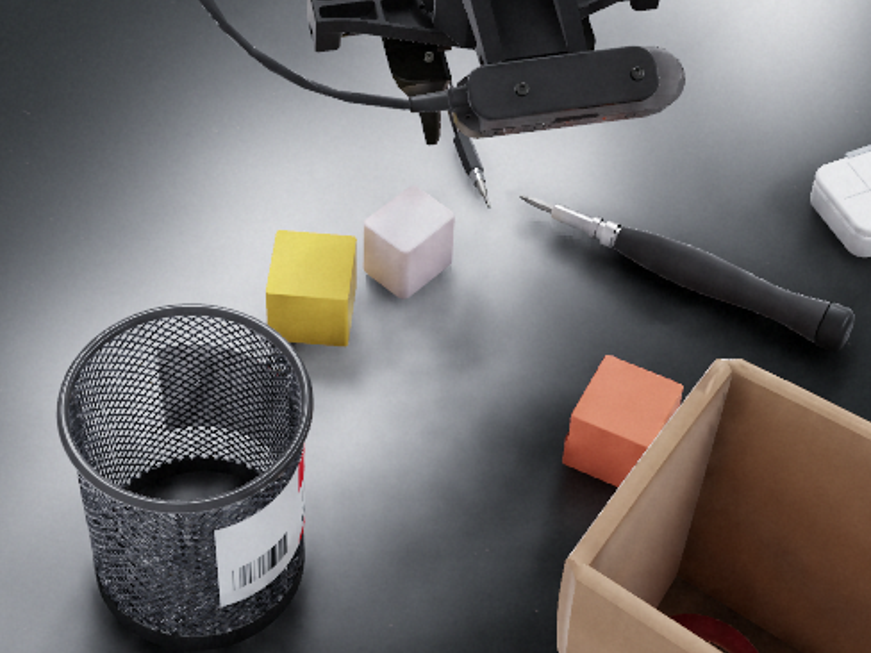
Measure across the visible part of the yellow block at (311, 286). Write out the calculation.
Real size ≈ 4.7 cm
Endpoints: (306, 343), (316, 231)
Apparent size = √((316 - 306)² + (343 - 231)²) = 112 px
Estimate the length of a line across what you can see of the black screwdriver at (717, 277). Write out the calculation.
Real size ≈ 15.3 cm
Endpoints: (523, 194), (849, 334)
Apparent size = √((849 - 523)² + (334 - 194)²) = 355 px
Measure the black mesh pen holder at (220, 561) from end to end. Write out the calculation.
Real size ≈ 12.9 cm
Endpoints: (158, 307), (245, 640)
Apparent size = √((245 - 158)² + (640 - 307)²) = 344 px
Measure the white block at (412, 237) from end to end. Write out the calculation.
Real size ≈ 4.6 cm
Endpoints: (367, 273), (449, 209)
Apparent size = √((449 - 367)² + (273 - 209)²) = 104 px
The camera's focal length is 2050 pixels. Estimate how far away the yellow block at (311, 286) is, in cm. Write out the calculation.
Depth = focal length · real size / apparent size = 2050 · 4.7 / 112 = 86.0 cm
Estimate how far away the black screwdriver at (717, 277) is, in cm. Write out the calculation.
Depth = focal length · real size / apparent size = 2050 · 15.3 / 355 = 88.4 cm
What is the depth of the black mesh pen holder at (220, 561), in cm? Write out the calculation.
Depth = focal length · real size / apparent size = 2050 · 12.9 / 344 = 76.9 cm
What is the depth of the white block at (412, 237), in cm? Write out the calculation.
Depth = focal length · real size / apparent size = 2050 · 4.6 / 104 = 90.7 cm
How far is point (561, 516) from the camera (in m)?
0.800
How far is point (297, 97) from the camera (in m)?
0.961
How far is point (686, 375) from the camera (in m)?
0.846
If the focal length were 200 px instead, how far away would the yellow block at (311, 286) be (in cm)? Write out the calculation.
Depth = focal length · real size / apparent size = 200 · 4.7 / 112 = 8.4 cm
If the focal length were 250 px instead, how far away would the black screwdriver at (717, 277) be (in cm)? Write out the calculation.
Depth = focal length · real size / apparent size = 250 · 15.3 / 355 = 10.8 cm
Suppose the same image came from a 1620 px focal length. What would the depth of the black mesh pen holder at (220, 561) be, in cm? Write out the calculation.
Depth = focal length · real size / apparent size = 1620 · 12.9 / 344 = 60.8 cm
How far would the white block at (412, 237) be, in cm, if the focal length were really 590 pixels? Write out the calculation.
Depth = focal length · real size / apparent size = 590 · 4.6 / 104 = 26.1 cm
